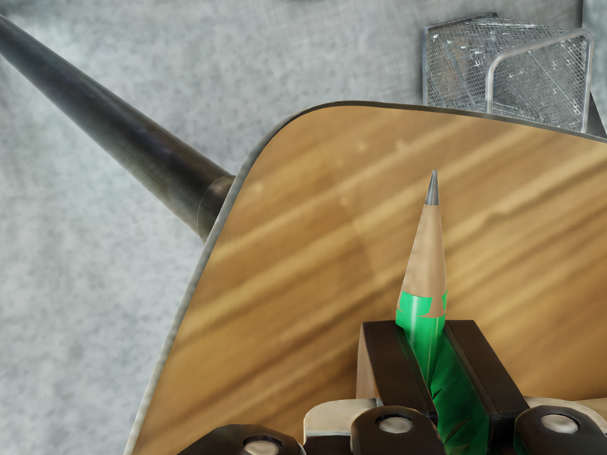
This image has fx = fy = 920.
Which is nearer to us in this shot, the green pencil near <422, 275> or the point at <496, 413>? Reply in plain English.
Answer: The point at <496, 413> is in front.
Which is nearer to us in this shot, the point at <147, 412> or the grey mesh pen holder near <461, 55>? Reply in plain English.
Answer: The point at <147, 412> is in front.
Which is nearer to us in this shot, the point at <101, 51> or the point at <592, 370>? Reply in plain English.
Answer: The point at <592, 370> is in front.
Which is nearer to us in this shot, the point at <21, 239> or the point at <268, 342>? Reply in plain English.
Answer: The point at <268, 342> is in front.
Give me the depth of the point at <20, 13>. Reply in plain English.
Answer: Estimated at 61.0 cm.
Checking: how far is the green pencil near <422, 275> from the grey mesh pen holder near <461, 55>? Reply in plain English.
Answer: Best guess: 63.3 cm.
